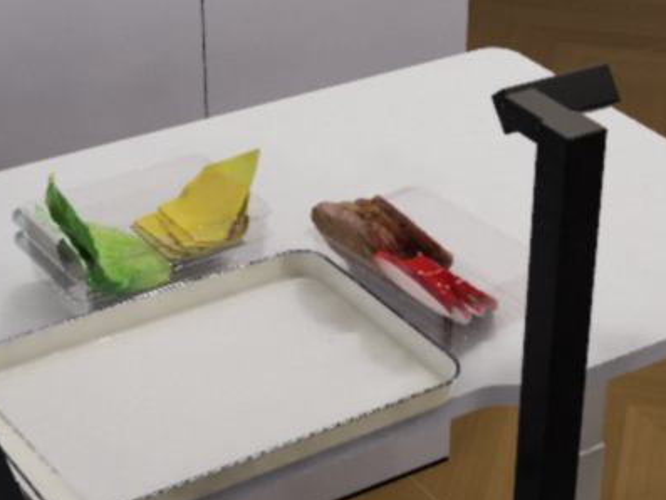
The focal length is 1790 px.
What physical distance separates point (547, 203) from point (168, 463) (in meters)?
0.481

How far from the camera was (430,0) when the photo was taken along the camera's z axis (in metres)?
2.368

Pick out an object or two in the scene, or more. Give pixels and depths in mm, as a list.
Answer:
- brown hamburger patty (344,232): 1586 mm
- yellow cheese slice (210,195): 1675 mm
- cream baking tray (311,269): 1648 mm
- red tomato slice (425,286): 1510 mm
- clear box (242,247): 1614 mm

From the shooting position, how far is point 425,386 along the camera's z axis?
4.925ft

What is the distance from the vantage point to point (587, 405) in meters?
1.995

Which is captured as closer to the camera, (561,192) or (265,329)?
(561,192)

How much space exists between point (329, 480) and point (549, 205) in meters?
1.662

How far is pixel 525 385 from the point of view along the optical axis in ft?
3.680

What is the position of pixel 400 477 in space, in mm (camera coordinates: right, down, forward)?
(103, 349, 2744)

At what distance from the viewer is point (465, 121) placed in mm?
1947

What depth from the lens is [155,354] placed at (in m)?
1.542

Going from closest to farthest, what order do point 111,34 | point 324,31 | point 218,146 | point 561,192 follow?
point 561,192 < point 218,146 < point 111,34 < point 324,31

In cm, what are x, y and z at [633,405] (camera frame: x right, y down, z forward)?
(49.3, 25.5, 292.0)

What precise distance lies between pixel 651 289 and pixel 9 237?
2.003ft

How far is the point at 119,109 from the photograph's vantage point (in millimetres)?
2184

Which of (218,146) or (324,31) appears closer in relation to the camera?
(218,146)

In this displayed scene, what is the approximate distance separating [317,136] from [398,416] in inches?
21.04

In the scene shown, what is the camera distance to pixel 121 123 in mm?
2193
